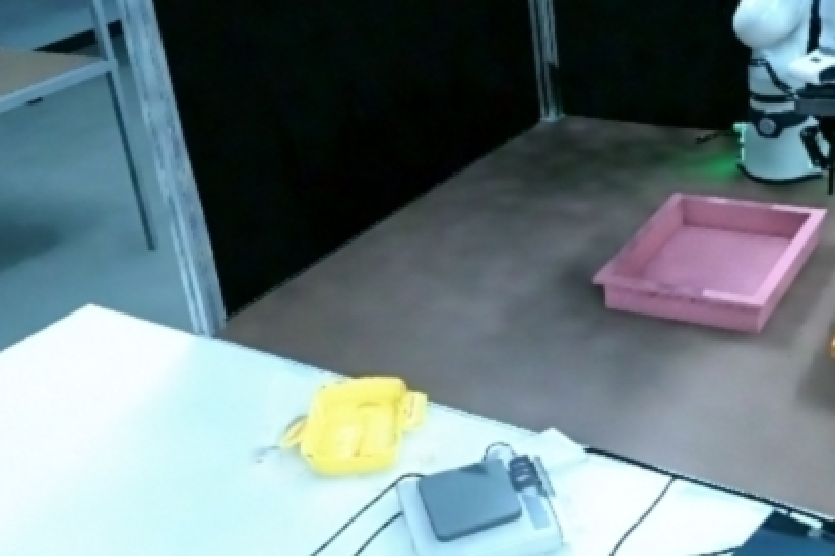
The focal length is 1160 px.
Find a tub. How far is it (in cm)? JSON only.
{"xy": [703, 264], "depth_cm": 205.9}
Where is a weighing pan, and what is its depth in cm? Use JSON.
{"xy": [454, 512], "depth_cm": 144.1}
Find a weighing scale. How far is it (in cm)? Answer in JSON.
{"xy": [551, 522], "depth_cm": 142.1}
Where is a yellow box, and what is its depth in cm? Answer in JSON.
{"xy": [307, 435], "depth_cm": 165.2}
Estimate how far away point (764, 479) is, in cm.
149.8
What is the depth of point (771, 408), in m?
1.641
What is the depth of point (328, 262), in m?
2.251
